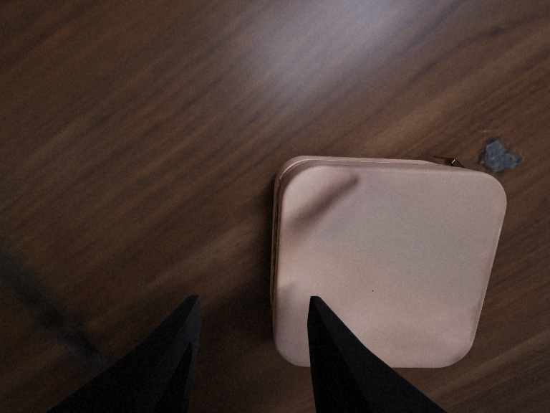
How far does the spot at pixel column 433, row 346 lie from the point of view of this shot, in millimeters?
148
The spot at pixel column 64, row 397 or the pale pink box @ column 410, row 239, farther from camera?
spot at pixel column 64, row 397
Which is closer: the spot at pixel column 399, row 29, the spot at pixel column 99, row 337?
spot at pixel column 399, row 29
